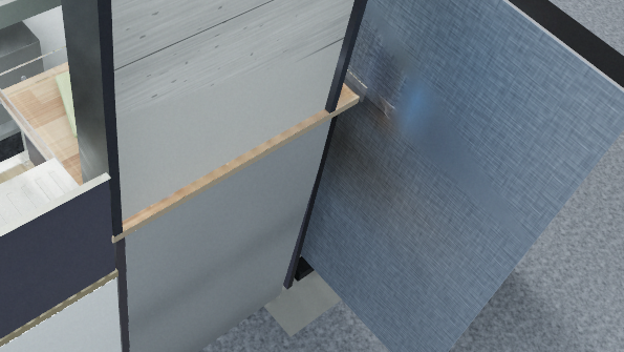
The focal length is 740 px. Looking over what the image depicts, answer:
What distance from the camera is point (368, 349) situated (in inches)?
52.54

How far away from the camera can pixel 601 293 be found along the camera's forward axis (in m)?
1.504

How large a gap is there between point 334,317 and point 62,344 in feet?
1.930

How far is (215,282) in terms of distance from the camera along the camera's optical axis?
1099 mm

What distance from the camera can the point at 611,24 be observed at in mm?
2055

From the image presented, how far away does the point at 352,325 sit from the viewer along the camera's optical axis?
4.456 feet

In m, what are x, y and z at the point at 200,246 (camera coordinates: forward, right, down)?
(0.973, -0.148, 0.093)

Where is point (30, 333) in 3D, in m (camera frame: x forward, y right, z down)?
(0.815, -0.316, 0.177)

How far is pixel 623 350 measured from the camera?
1432 mm

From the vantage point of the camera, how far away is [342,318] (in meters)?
1.362

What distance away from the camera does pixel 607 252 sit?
1.571 metres

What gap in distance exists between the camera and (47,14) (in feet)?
4.727

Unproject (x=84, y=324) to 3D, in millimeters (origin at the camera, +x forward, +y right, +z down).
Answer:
(891, -279, 181)
